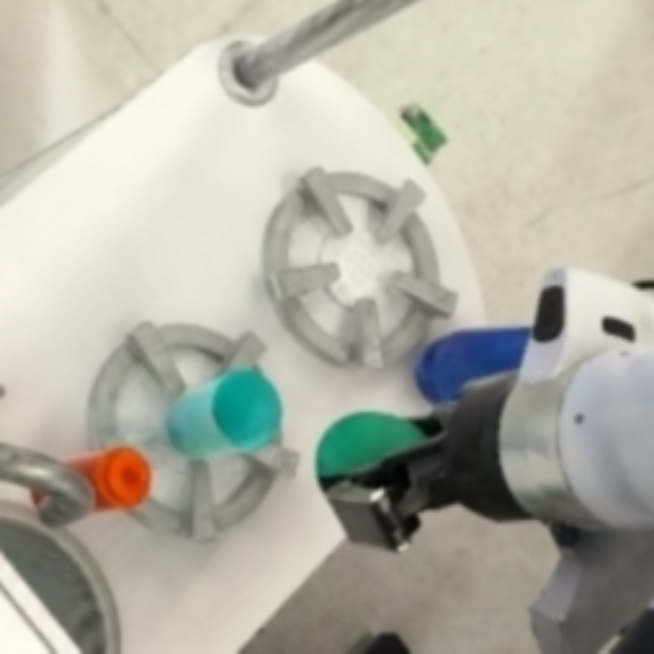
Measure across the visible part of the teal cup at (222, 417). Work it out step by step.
Physical size: about 4.4 cm
Endpoints: (206, 383), (239, 450)
Size in pixels = sqrt((239 - 206)^2 + (450 - 383)^2) = 75 px
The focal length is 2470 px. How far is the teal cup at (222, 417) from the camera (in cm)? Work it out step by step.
Distance from the camera = focal length * physical size / size in pixels = 2470 * 4.4 / 75 = 144.9 cm
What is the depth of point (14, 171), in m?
1.81
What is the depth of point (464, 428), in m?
1.26
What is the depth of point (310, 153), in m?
1.63
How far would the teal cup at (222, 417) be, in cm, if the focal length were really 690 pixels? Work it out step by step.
Distance from the camera = focal length * physical size / size in pixels = 690 * 4.4 / 75 = 40.5 cm
